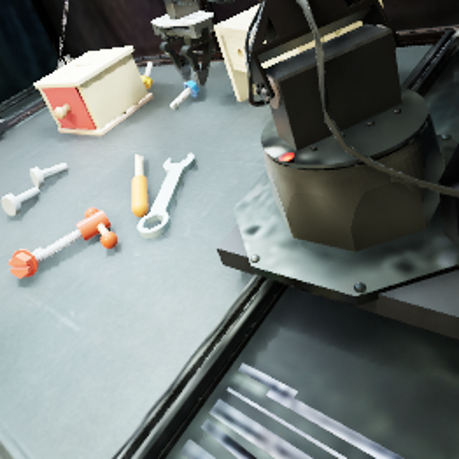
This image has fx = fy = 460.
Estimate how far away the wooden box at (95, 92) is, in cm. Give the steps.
Physical size ≈ 19.2 cm
Edges: (52, 116), (138, 70)
Apparent size = √((138 - 52)² + (116 - 70)²) = 98 px
Depth = focal length × physical size / apparent size = 460 × 19.2 / 98 = 90.1 cm
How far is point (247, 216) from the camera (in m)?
0.421
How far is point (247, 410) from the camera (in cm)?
30.9
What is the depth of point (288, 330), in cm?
35.2
